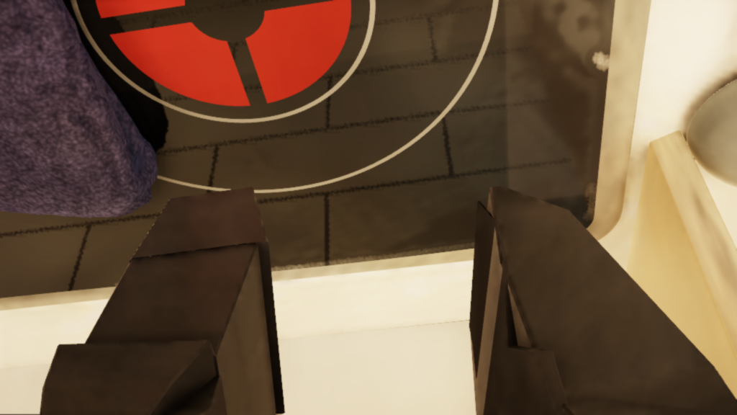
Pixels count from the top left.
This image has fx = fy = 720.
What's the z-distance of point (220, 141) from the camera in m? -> 0.168
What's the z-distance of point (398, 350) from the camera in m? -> 0.231
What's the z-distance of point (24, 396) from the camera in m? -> 0.242
